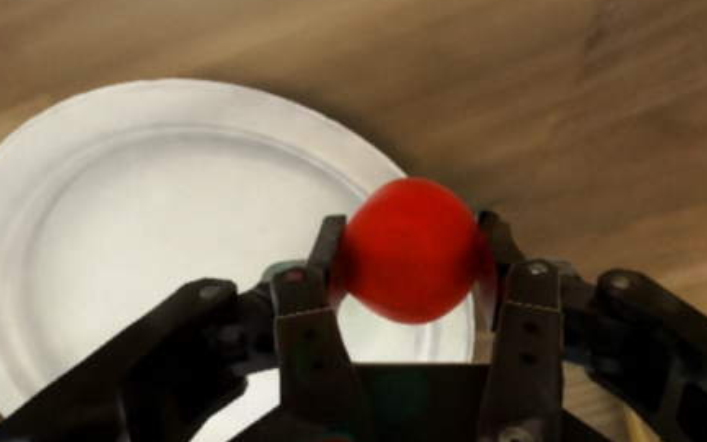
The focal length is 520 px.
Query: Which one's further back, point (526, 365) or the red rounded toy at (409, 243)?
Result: The red rounded toy at (409, 243).
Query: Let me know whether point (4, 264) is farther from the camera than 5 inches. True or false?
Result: True.
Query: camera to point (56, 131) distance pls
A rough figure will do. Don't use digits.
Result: Eight inches.
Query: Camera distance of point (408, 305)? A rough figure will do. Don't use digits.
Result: Six inches.
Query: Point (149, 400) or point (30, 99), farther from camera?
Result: Point (30, 99).
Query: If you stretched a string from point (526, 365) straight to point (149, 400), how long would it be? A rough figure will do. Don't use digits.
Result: Three inches.
